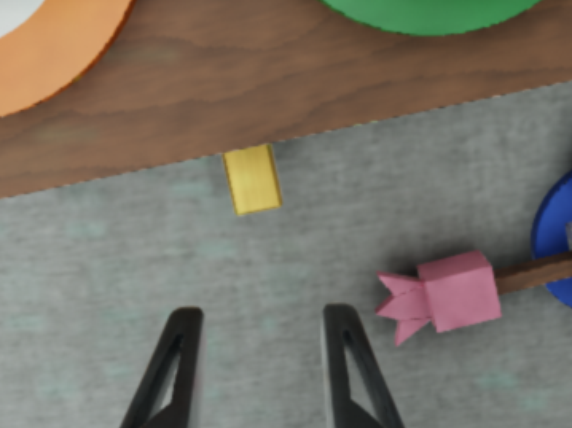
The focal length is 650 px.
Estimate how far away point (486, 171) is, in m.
0.17
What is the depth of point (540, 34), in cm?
9.9
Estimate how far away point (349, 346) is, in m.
0.10
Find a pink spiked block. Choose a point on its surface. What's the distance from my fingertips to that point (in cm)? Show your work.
Where the fingertips would meet: pixel (271, 312), depth ≈ 10.8 cm
Pink spiked block: pixel (470, 303), depth ≈ 16.5 cm
Ahead = object depth - fingertip depth = 16.5 - 10.8 = 5.7 cm
Right of the fingertips ≈ 5.0 cm
Down from the fingertips ≈ 1.0 cm
Total distance = √(ahead² + right² + down²) = √(5.7² + 5.0² + 1.0²) = 7.6 cm
